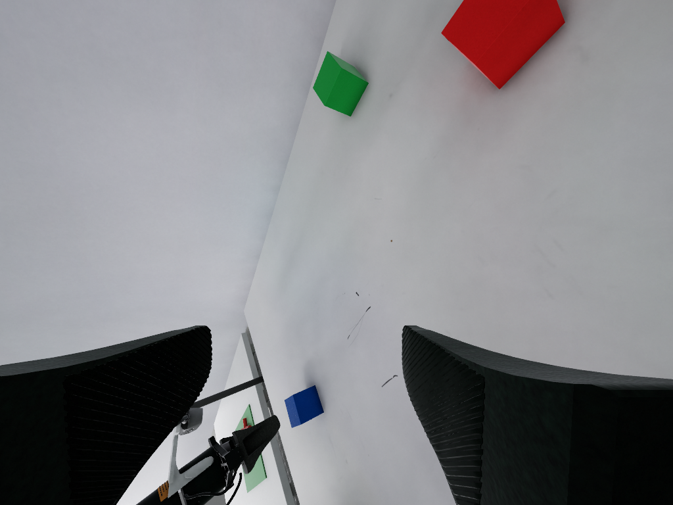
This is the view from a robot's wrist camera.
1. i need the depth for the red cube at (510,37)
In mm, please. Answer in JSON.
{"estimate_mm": 167}
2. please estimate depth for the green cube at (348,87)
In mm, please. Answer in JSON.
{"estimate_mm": 322}
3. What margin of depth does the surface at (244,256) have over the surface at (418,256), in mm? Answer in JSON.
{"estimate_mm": 397}
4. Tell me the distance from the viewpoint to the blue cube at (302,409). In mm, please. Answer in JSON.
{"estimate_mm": 431}
